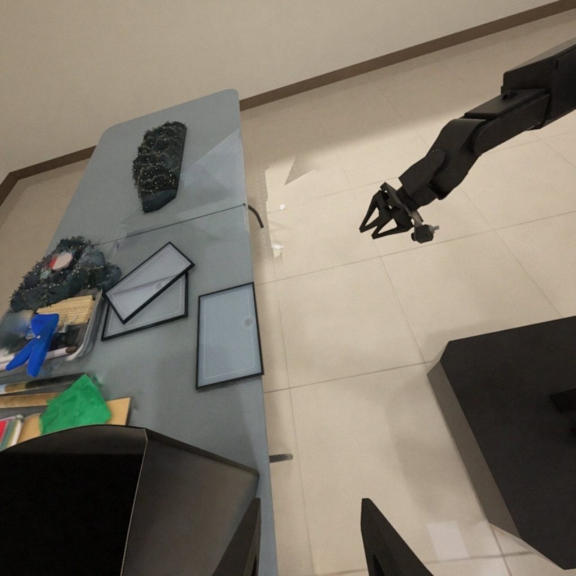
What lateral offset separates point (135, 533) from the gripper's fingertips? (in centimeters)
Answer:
From here, 11.2 centimeters left.
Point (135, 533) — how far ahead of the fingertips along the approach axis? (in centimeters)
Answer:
Close to 6.3 centimeters.
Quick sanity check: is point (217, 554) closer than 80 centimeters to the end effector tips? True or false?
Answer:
True
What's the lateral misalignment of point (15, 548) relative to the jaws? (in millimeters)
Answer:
Probably 235 millimeters left.
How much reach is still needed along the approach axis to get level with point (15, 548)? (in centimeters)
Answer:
9.5 centimeters in the pointing direction.
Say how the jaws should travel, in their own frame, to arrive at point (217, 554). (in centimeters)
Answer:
Go 8.9 centimeters left, 25.1 centimeters down and 16.2 centimeters forward.
